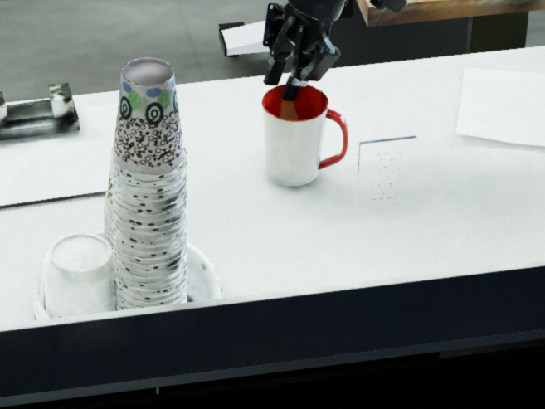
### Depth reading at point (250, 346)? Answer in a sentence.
As far as I can tell, point (250, 346) is 281 centimetres from the camera.

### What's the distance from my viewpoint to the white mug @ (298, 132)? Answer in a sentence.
The range from the camera to the white mug @ (298, 132) is 305 centimetres.

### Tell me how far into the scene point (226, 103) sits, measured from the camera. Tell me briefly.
The range from the camera to point (226, 103) is 327 centimetres.

